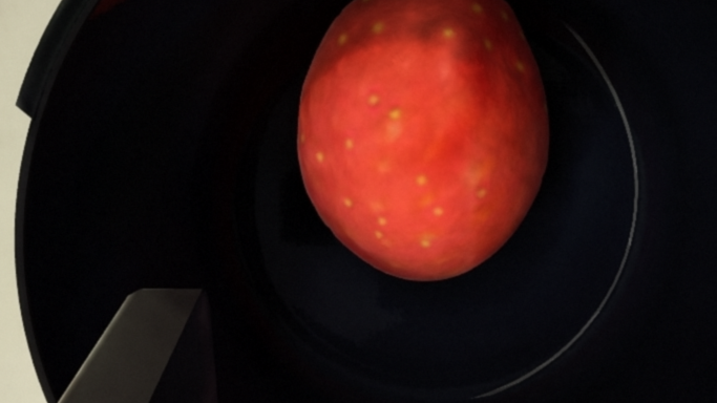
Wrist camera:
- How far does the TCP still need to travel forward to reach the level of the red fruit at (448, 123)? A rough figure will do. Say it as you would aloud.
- six centimetres
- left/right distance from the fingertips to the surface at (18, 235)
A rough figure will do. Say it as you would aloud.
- six centimetres left
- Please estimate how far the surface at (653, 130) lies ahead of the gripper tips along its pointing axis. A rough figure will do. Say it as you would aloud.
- eleven centimetres
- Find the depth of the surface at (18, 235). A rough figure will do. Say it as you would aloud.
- eleven centimetres
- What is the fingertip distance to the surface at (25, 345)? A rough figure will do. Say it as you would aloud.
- seventeen centimetres
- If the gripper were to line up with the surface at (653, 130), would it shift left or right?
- right
